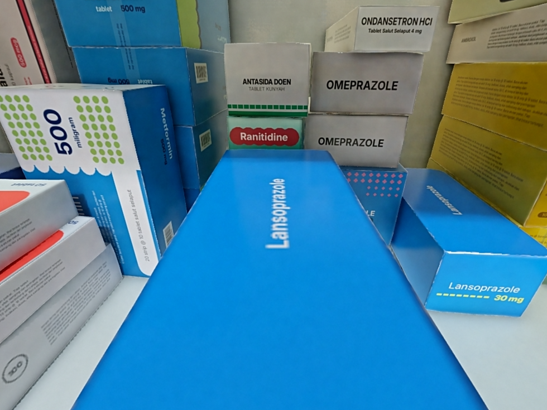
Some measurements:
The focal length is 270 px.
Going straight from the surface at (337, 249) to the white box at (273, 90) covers 17 cm.
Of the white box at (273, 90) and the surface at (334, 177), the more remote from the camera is the white box at (273, 90).
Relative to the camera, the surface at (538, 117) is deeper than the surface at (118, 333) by 15 cm.
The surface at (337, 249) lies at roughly 9 cm from the camera.
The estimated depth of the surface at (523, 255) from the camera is 19 cm.
